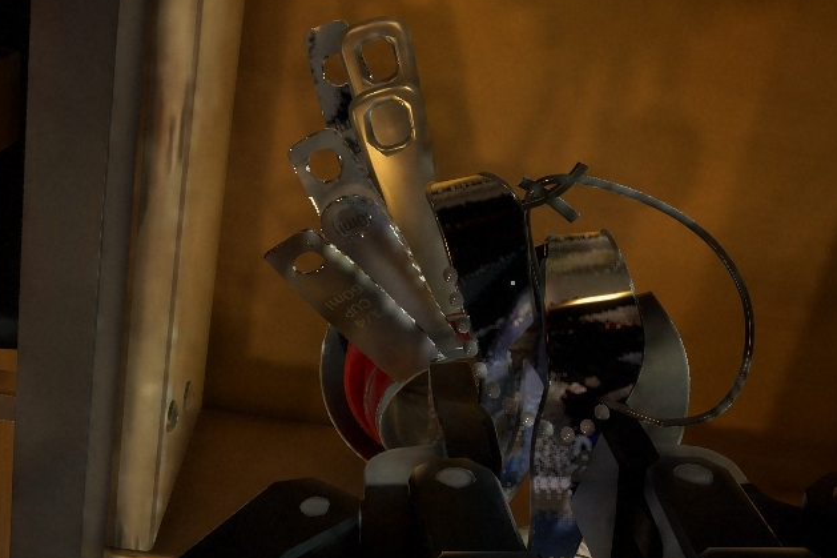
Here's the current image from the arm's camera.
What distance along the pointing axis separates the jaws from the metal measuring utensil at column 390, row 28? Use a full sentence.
For the fingertips to be even with the metal measuring utensil at column 390, row 28, the arm must advance 11.2 cm.
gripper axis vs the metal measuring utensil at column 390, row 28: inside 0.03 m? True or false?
False.
